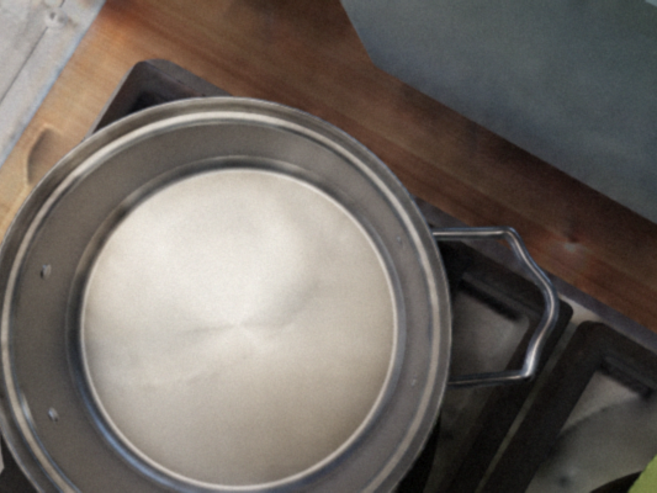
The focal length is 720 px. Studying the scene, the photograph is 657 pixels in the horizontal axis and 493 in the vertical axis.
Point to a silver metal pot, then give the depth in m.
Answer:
(275, 351), 0.178 m

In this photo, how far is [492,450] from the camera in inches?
7.23

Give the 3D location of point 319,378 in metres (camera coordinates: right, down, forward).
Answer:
(-0.002, 0.032, 0.177)

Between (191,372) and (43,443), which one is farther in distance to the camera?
(191,372)

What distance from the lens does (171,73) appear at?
0.208 m

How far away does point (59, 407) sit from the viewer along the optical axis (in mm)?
166

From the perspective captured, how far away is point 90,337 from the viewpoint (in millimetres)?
180

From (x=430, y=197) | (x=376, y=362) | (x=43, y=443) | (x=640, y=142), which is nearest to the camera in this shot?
(x=640, y=142)

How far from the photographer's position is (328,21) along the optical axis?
0.716 feet

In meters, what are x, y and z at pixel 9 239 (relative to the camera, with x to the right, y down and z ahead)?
(-0.068, -0.001, 0.153)

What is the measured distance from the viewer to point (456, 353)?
19.6 centimetres

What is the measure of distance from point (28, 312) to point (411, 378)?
0.087m

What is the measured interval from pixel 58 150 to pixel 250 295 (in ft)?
0.275

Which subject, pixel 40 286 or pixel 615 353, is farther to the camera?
pixel 615 353

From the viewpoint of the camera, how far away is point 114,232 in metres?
0.182

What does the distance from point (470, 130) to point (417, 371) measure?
0.281 feet

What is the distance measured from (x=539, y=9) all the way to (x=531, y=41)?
0.012 metres

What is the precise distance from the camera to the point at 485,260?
0.188 meters
